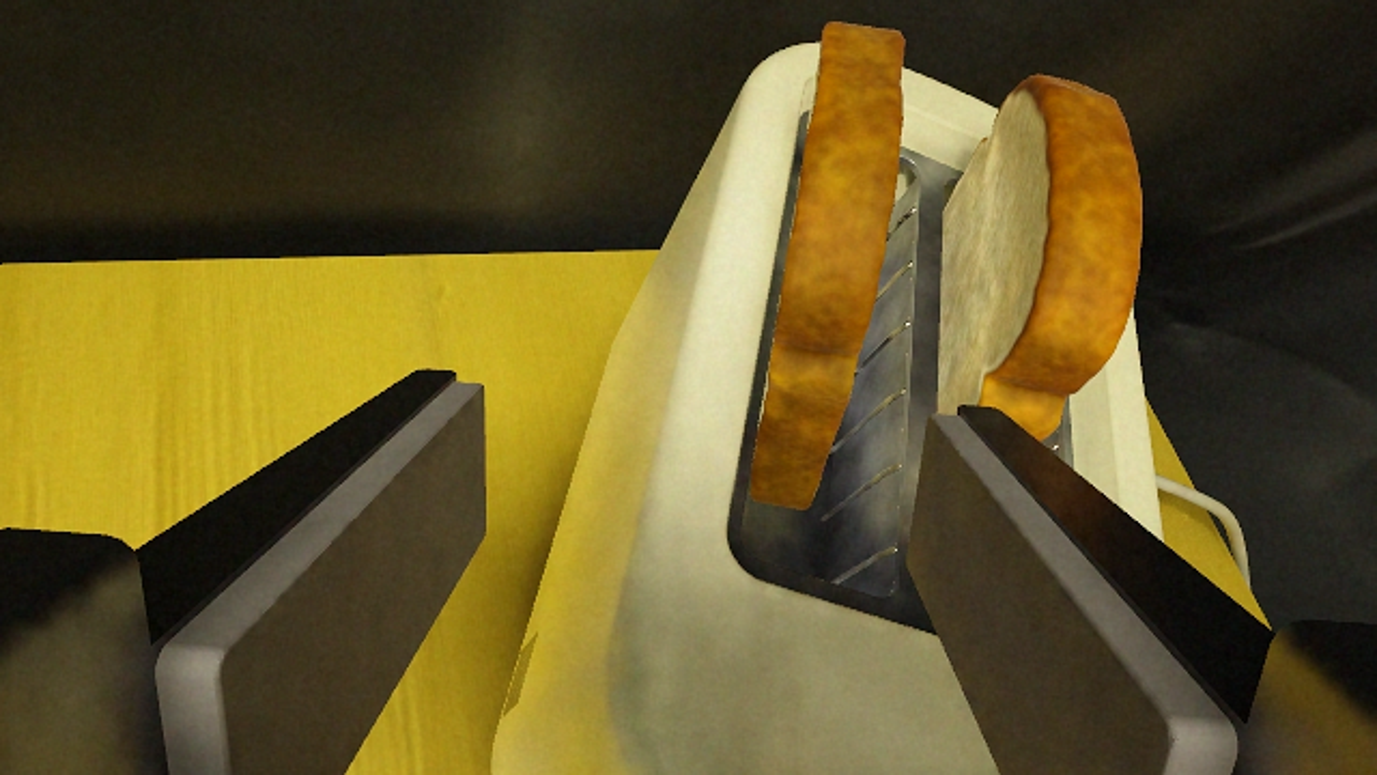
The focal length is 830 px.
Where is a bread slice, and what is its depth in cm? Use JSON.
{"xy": [829, 196], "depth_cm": 14.6}
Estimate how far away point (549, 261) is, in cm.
37.2
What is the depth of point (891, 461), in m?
0.20
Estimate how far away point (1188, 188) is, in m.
0.44
